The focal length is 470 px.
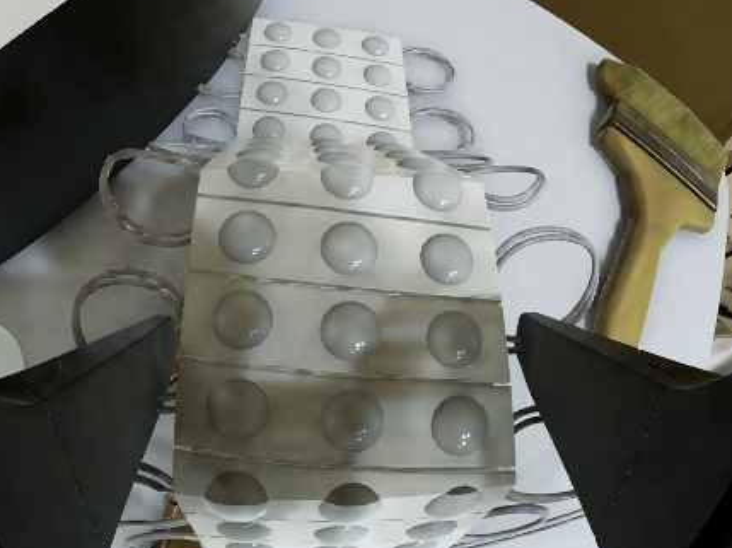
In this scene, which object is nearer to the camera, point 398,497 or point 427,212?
point 398,497

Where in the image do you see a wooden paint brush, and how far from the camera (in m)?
[673, 166], 0.220 m

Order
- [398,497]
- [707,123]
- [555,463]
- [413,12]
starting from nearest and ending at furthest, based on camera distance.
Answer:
1. [398,497]
2. [555,463]
3. [413,12]
4. [707,123]

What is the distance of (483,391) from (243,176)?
0.08 meters

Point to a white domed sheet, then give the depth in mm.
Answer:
[292, 402], 98 mm

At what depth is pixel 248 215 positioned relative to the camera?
0.355 feet

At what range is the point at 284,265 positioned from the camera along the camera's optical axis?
0.355 feet

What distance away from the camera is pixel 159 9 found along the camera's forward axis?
0.13m

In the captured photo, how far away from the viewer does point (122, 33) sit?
0.401 feet

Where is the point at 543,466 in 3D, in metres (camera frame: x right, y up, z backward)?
(0.074, -0.079, -0.172)

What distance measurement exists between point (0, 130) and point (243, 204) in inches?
3.28

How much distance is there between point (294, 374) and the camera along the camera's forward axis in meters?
0.10

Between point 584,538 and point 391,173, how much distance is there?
172mm

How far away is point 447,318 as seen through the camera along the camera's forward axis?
4.26 inches

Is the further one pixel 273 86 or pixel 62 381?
pixel 273 86

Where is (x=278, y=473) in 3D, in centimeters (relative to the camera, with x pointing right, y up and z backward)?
(-1.8, -4.3, -9.2)

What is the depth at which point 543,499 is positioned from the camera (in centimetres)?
10.8

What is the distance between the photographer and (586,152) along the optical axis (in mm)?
227

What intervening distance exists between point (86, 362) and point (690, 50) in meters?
0.48
